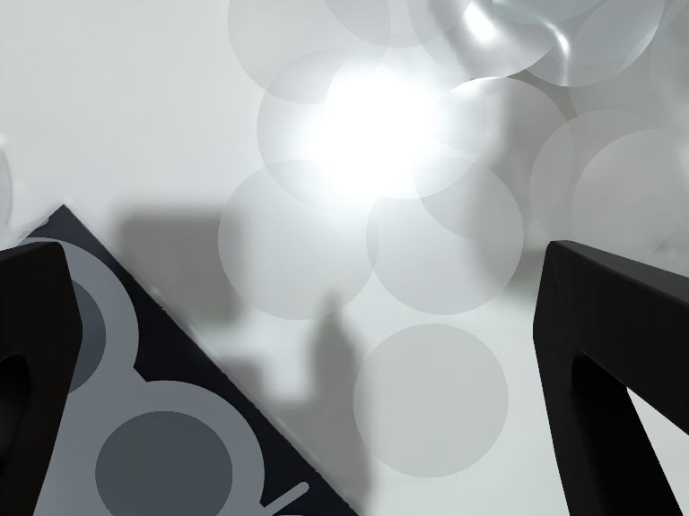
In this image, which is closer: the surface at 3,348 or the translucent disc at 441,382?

the surface at 3,348

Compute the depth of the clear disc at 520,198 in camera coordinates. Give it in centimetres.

about 27 centimetres

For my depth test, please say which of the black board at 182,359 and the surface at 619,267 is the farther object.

the black board at 182,359

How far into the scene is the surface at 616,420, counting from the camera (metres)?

about 0.07 metres

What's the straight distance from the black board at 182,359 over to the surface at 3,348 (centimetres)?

about 20 centimetres

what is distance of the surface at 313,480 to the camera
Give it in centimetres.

about 27 centimetres

